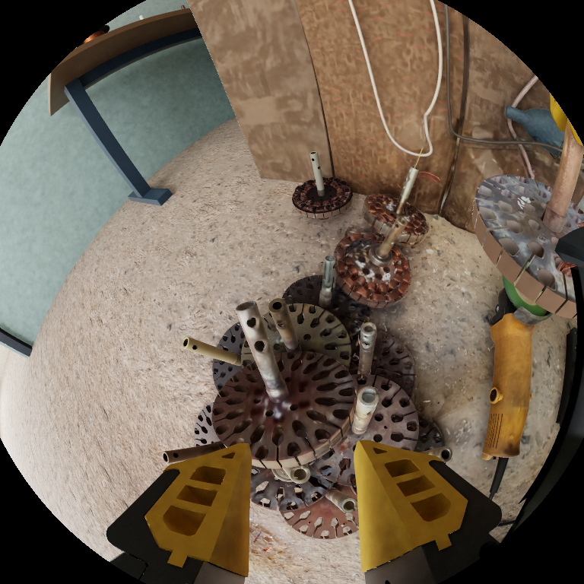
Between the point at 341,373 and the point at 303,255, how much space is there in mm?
280

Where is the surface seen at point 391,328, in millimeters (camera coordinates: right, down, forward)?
(158, 57, 328)

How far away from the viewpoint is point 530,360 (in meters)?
0.18

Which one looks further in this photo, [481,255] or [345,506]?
[481,255]

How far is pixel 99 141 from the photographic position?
0.53m

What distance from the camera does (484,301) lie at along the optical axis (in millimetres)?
298

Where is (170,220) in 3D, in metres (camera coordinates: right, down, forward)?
(-0.416, -0.246, 0.667)

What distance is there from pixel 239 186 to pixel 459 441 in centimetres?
81.7

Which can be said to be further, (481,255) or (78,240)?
(78,240)

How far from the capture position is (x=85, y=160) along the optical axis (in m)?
0.67

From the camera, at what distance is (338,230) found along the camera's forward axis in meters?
0.45

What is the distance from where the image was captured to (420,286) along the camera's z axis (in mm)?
348

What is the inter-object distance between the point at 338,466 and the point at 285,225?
46.5 cm

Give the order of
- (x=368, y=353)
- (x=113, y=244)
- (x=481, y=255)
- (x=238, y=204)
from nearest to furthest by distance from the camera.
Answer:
(x=368, y=353)
(x=481, y=255)
(x=238, y=204)
(x=113, y=244)

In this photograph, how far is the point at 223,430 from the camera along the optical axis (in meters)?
0.17

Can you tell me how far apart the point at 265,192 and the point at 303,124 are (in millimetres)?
233

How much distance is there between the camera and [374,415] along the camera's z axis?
21.7cm
